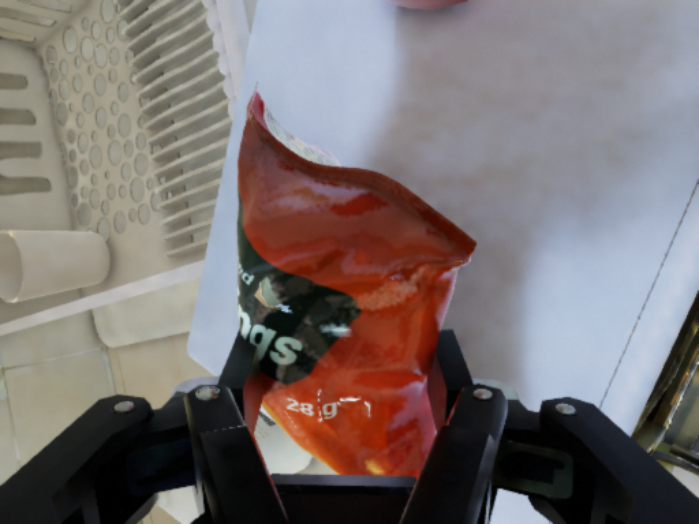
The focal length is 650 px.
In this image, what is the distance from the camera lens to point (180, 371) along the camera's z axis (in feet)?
2.250

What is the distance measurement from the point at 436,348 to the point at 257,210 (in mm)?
64

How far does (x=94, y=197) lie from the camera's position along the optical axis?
74.9cm

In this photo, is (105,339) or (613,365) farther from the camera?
(105,339)

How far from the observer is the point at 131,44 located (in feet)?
2.034

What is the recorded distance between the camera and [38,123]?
0.727 m

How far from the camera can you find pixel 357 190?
17.8cm

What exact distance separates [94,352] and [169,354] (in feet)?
0.408

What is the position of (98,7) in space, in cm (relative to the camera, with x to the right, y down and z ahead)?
(-25.5, -25.9, 65.7)

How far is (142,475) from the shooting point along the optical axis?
0.148 m

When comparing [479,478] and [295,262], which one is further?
[295,262]

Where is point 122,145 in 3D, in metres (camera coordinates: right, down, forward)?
(-0.234, -0.120, 0.663)

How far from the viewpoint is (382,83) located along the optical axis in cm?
25.6

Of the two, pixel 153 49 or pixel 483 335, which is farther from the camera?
pixel 153 49

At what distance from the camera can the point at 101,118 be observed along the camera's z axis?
0.726m

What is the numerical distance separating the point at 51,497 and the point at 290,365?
0.257ft

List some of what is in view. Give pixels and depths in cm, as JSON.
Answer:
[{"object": "red bag", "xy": [326, 325], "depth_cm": 17.1}, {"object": "white dish rack", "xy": [41, 264], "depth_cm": 61.7}]

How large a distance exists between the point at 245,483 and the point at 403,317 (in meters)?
0.063
